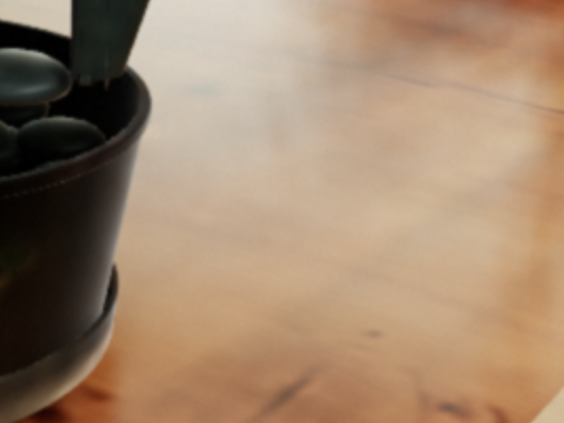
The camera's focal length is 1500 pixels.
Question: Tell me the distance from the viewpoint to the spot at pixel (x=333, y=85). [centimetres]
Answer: 56.2

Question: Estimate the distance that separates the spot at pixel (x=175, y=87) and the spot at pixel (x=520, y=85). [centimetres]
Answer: 13.6

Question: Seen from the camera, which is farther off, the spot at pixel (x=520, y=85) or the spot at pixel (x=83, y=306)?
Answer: spot at pixel (x=520, y=85)

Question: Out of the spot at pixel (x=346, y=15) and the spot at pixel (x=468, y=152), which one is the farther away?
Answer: spot at pixel (x=346, y=15)

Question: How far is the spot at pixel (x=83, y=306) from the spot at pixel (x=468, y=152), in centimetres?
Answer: 20.9

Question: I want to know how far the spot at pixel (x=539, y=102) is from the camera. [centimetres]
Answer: 56.4

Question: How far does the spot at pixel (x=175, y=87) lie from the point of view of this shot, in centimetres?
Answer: 54.5

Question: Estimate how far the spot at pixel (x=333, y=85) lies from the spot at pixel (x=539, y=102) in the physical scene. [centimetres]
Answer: 7.8

